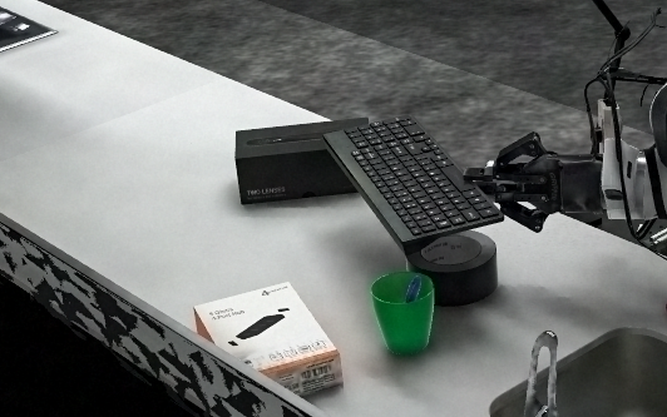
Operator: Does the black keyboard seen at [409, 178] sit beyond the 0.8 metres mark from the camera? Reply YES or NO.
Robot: YES.
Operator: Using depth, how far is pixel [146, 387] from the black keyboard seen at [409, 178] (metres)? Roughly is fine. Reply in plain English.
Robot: 0.4 metres
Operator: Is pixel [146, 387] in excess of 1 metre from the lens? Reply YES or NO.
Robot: YES.
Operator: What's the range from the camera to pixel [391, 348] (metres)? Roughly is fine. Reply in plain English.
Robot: About 1.9 metres from the camera.
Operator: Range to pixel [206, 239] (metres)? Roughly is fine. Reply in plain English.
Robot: Somewhere near 2.3 metres.
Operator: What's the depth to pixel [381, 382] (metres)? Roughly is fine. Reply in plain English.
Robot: 1.9 metres or so.
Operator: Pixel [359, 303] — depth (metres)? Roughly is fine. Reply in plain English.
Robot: Maybe 2.1 metres.
